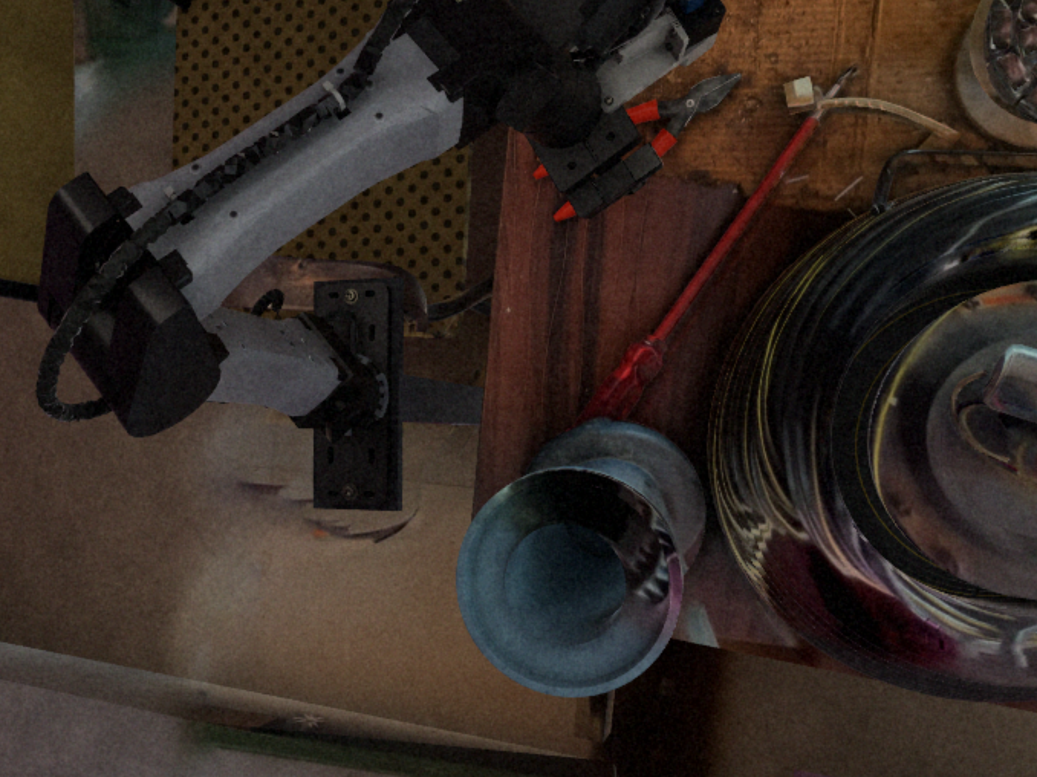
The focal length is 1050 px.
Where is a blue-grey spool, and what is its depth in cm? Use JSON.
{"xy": [614, 555], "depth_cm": 85.7}
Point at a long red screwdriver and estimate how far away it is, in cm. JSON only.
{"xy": [621, 386], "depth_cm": 84.0}
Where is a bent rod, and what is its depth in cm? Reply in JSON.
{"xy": [1001, 156], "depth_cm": 75.7}
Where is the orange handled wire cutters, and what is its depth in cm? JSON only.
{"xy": [699, 97], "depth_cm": 82.7}
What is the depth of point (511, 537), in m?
0.706
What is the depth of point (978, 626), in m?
0.678
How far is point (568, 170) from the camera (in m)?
0.712
